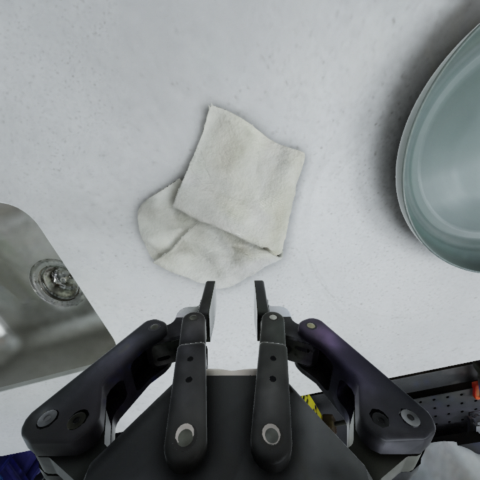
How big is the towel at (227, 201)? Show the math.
True size ~ 18.4 cm
Opposite edges: (186, 277), (264, 135)
Size in pixels = sqrt((264 - 186)**2 + (277 - 135)**2) = 162 px
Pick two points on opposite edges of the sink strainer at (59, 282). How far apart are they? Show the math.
True size ~ 7.8 cm
Opposite edges: (48, 266), (69, 298)
Size in pixels = sqrt((69 - 48)**2 + (298 - 266)**2) = 38 px
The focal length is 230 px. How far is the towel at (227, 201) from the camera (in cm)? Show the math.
Distance = focal length * true size / size in pixels = 230 * 18.4 / 162 = 26.1 cm
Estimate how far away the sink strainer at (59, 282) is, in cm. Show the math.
Distance = focal length * true size / size in pixels = 230 * 7.8 / 38 = 47.2 cm
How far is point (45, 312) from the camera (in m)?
0.508
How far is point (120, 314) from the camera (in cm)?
32.2
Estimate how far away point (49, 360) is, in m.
0.434
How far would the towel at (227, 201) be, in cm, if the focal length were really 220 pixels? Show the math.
Distance = focal length * true size / size in pixels = 220 * 18.4 / 162 = 25.0 cm
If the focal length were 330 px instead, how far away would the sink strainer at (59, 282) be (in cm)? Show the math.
Distance = focal length * true size / size in pixels = 330 * 7.8 / 38 = 67.7 cm
